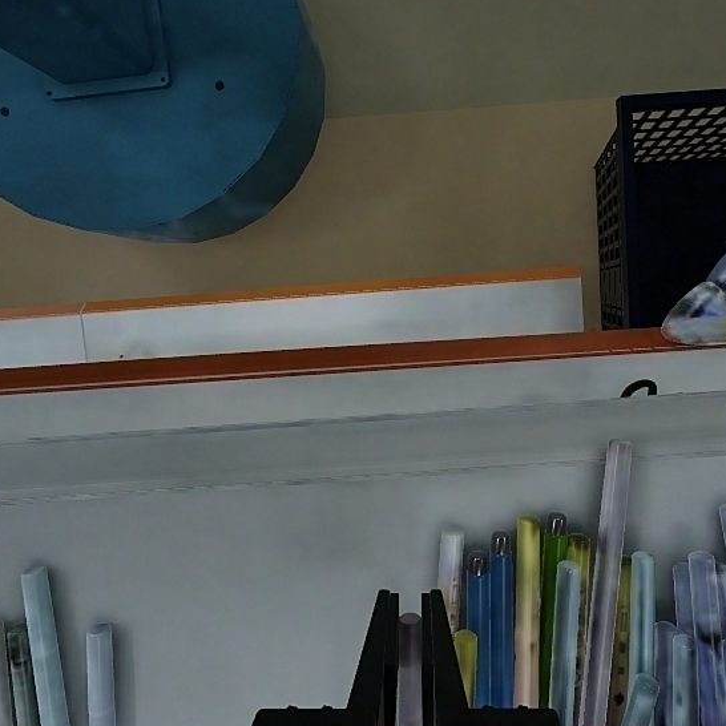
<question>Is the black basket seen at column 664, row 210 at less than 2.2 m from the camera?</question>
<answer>yes</answer>
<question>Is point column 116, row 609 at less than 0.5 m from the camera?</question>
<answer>yes</answer>
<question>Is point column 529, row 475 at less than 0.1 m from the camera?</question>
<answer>no</answer>
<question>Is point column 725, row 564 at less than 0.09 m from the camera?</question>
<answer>no</answer>
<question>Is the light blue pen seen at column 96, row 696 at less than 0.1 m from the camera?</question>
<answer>no</answer>
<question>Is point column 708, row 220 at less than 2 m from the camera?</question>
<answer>yes</answer>
